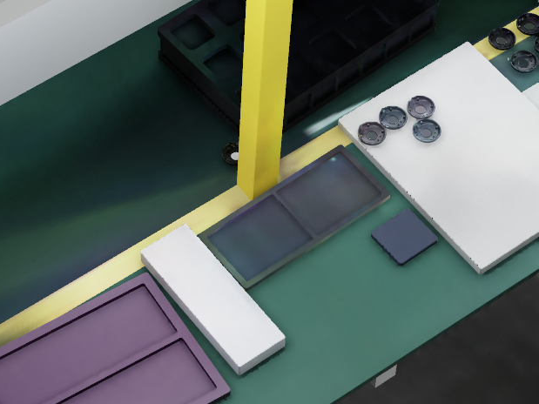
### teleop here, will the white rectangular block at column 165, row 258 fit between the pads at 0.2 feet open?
No.

